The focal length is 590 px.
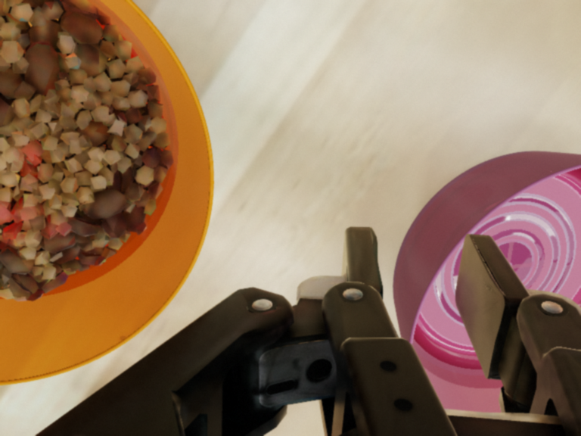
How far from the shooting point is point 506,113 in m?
0.216

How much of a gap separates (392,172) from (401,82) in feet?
0.106

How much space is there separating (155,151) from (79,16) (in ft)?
0.140

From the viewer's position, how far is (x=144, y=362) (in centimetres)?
9.7

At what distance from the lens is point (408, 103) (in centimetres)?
20.7

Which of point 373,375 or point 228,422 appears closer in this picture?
point 373,375

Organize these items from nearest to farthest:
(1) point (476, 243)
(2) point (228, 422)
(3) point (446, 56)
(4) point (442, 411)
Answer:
(4) point (442, 411), (2) point (228, 422), (1) point (476, 243), (3) point (446, 56)

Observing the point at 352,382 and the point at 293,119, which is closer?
the point at 352,382

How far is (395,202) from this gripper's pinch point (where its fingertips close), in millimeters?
58

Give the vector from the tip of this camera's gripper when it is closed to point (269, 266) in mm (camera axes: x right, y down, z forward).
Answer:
(-42, 6, 55)

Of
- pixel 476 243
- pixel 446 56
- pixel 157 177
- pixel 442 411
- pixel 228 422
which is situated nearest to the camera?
pixel 442 411

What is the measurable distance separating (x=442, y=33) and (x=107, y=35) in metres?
0.108

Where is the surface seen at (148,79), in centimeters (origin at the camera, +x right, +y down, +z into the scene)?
(-4.2, -4.1, 17.4)

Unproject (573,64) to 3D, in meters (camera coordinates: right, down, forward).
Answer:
(0.102, -0.055, 0.214)

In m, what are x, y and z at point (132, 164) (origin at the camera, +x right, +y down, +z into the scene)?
(-0.048, -0.016, 0.179)

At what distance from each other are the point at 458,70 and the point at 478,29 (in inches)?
0.57

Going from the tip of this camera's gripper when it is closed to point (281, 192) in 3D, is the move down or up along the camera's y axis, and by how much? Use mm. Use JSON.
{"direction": "up", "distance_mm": 21}

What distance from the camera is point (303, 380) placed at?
119 mm

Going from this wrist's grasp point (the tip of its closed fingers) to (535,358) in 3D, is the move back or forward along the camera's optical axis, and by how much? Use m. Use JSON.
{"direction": "back", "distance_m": 0.060}

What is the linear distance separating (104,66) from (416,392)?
0.130 metres

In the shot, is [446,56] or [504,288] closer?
[504,288]

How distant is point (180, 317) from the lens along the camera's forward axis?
0.223 meters

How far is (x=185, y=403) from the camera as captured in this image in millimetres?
92

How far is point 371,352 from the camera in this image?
0.311 feet

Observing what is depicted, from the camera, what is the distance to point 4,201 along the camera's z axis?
174 mm

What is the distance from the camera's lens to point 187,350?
0.101m
